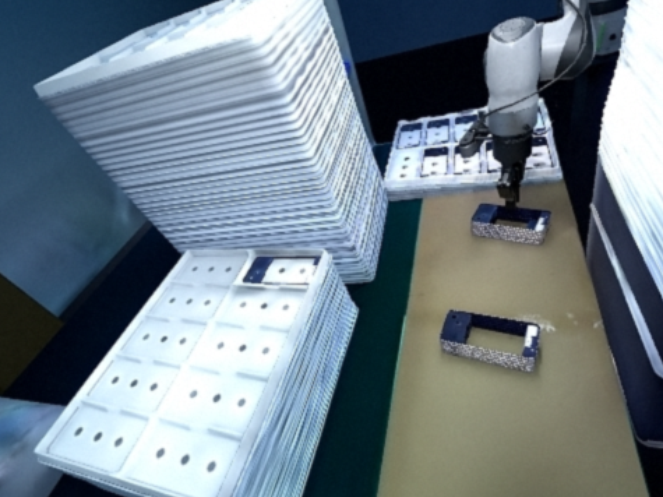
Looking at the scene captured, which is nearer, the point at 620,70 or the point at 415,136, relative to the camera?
the point at 620,70

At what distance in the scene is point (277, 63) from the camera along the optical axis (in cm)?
60.3

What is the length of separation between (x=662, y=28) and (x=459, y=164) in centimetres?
69.6

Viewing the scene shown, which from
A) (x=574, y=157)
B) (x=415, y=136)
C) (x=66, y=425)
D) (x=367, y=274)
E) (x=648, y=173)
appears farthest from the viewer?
(x=574, y=157)

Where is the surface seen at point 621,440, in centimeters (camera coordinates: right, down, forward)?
(42.6, 28.1, 51.8)

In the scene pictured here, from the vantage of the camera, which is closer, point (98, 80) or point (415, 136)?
point (98, 80)

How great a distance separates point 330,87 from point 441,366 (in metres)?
0.617

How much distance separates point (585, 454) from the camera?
52.0 centimetres

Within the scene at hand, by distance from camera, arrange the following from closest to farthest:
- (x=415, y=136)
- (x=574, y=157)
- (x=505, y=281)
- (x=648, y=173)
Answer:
(x=648, y=173) < (x=505, y=281) < (x=415, y=136) < (x=574, y=157)

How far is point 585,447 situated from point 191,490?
1.841 feet

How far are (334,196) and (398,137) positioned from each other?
2.115ft

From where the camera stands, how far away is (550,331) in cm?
67.5

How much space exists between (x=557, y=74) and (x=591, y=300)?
43.0cm

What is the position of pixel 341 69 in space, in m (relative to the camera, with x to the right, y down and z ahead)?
(0.026, -0.423, 0.900)

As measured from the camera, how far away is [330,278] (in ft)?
2.457

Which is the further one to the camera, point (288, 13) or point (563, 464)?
point (288, 13)

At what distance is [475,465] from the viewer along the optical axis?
55.6cm

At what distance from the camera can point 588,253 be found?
75.6 cm

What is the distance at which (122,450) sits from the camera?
1.874 ft

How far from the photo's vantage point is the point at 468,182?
1033 mm

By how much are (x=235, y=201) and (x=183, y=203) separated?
0.126 meters

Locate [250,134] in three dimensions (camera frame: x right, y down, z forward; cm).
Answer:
(-14.1, -20.1, 67.9)

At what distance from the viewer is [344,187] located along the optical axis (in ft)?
2.720
